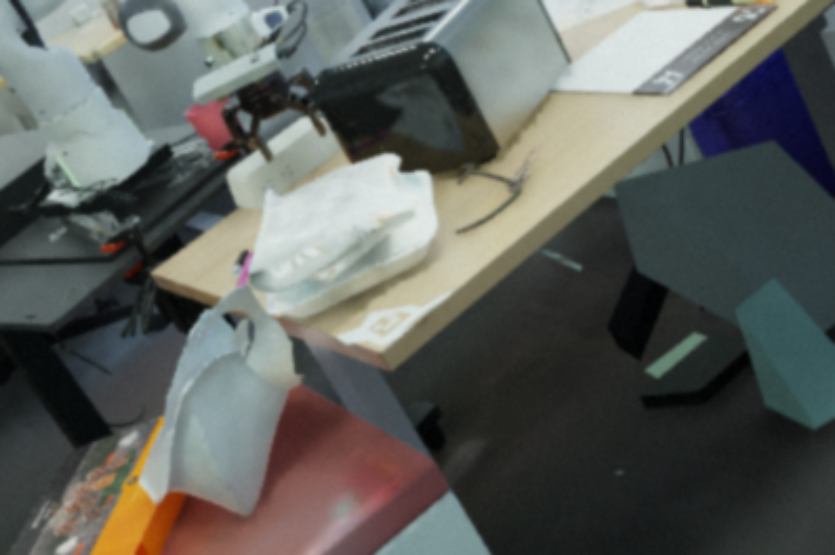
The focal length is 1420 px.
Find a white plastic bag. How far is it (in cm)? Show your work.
Location: (356, 200)
Endpoints: (252, 253), (399, 179)
Span in pixels = sqrt((399 - 252)^2 + (253 - 179)^2) = 165 px
True span ≈ 20.7 cm
Distance = focal length * true span / span in pixels = 1420 * 20.7 / 165 = 178.1 cm
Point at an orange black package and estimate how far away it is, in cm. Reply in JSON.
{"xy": [76, 535], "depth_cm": 185.3}
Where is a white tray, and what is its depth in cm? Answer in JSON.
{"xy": [411, 255], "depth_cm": 167.7}
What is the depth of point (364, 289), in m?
1.71
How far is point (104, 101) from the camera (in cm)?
232.7
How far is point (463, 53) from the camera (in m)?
1.84
